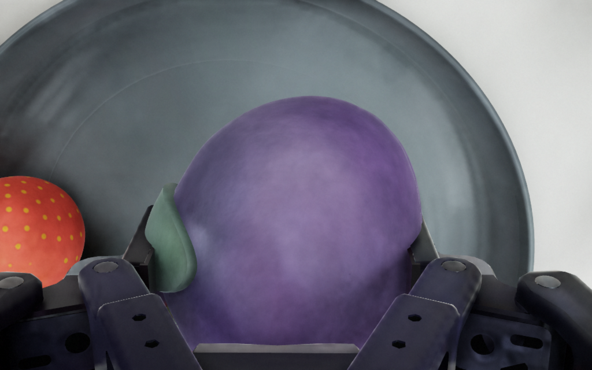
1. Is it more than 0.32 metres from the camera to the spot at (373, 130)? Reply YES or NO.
NO.
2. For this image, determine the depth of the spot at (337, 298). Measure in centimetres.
That's 14.9 centimetres.
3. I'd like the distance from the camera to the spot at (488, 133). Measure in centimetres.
I'd say 27.4 centimetres.
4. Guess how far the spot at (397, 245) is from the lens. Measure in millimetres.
Looks like 160 millimetres.
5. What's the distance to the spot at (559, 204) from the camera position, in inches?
12.5 inches or so.
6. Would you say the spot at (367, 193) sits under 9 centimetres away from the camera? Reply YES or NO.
NO.
